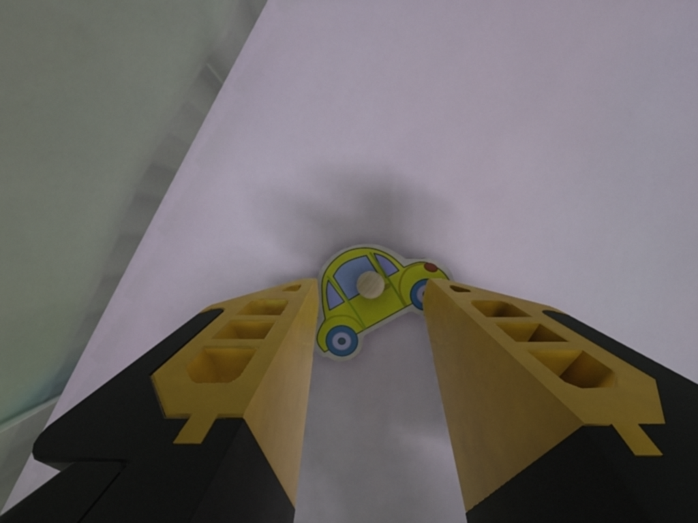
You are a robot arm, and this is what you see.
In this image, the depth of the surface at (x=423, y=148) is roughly 12.2 cm.
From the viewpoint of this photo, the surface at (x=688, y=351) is 12.9 cm away.
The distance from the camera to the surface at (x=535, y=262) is 12.6 cm.
